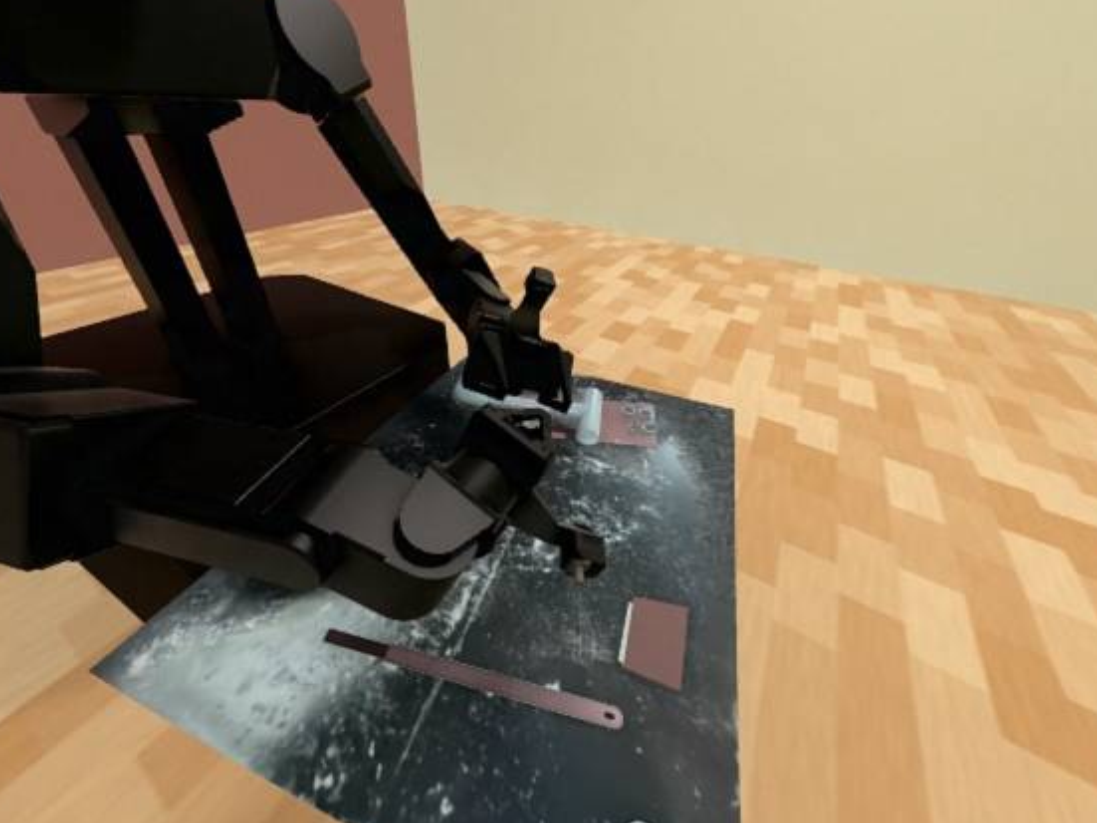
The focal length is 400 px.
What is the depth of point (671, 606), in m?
0.388
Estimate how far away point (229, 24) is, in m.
0.456
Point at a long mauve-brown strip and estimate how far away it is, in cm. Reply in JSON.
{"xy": [393, 656], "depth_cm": 34.8}
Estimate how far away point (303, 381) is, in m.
0.636
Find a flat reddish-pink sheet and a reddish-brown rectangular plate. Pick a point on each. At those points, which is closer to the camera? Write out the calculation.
Flat reddish-pink sheet: pixel (608, 425), depth ≈ 61.3 cm
Reddish-brown rectangular plate: pixel (661, 620), depth ≈ 37.7 cm
Depths: 37.7 < 61.3
Answer: reddish-brown rectangular plate
